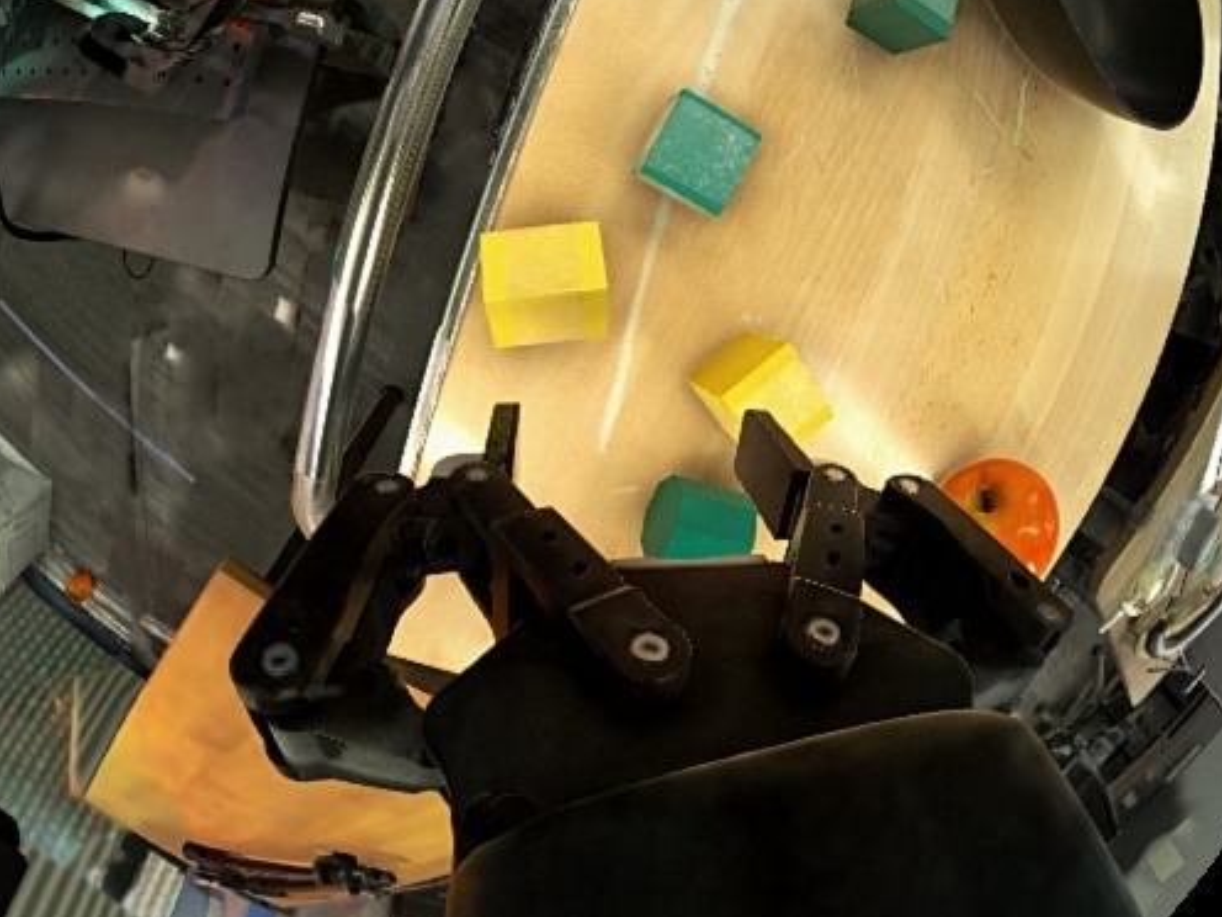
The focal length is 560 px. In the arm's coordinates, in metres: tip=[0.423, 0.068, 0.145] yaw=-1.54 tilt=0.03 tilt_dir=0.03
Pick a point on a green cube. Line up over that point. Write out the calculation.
Green cube: at (907, 11)
Where the gripper would land: (605, 367)
Gap right in the image ≈ 0.097 m
Gap up in the image ≈ 0.152 m
Image right, in the arm's axes = (cos(yaw), sin(yaw)) = (cos(-1.54), sin(-1.54)) = (0.031, -1.000)
Image up, in the arm's axes = (-sin(yaw), cos(yaw)) = (1.000, 0.031)
Move = gap right × image right + gap up × image up = 0.097 × (0.031, -1.000) + 0.152 × (1.000, 0.031) = (0.155, -0.092) m
Target = tip + move = (0.423, 0.068) + (0.155, -0.092) = (0.578, -0.024) m
Distance to move = √(0.155² + (-0.092)²) = 0.180 m
Lined up before the move (within 0.02 m)? 0.180 ≥ 0.02, so no
